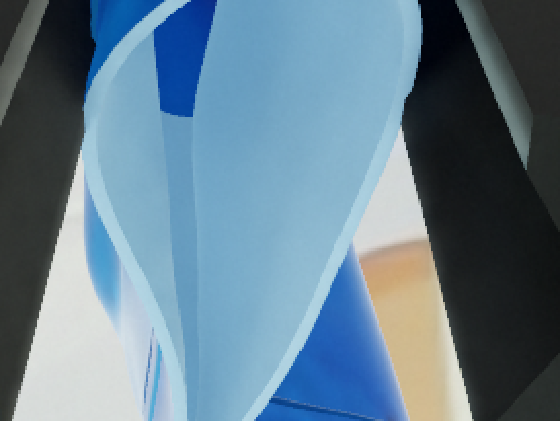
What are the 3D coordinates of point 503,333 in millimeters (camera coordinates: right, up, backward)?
(12, -7, -77)

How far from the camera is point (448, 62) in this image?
0.354ft

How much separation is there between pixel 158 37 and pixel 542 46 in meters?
0.220

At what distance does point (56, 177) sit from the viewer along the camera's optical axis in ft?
0.313

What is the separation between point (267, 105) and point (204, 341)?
38 millimetres

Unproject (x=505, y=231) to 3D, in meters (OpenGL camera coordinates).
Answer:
(0.013, -0.001, -0.084)

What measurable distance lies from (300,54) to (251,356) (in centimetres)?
3.3

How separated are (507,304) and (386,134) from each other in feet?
0.126

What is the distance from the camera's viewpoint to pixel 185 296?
262 millimetres

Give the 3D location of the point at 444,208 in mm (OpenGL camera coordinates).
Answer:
(11, 0, -93)

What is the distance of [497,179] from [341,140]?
3.6cm

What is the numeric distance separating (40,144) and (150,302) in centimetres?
3.8

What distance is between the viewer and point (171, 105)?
0.934 ft

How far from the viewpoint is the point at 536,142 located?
0.216 feet

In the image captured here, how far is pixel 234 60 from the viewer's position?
16.3 cm

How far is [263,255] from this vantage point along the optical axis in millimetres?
146

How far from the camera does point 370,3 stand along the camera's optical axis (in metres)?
0.117

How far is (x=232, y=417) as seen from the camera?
0.154 metres
